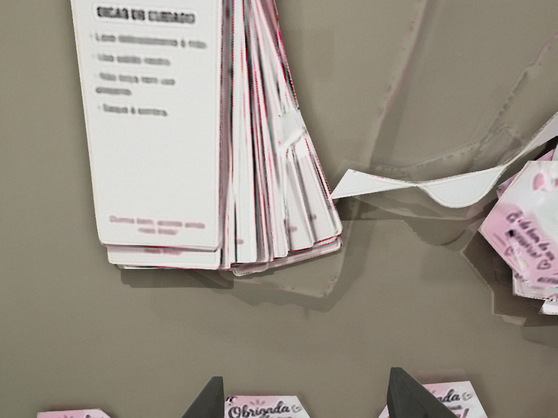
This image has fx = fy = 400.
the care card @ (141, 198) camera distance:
13.4 cm
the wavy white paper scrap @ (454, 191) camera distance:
13.0 cm
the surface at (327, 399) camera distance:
18.1 cm
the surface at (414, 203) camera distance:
14.4 cm
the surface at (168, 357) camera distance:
17.3 cm
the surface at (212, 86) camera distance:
12.0 cm
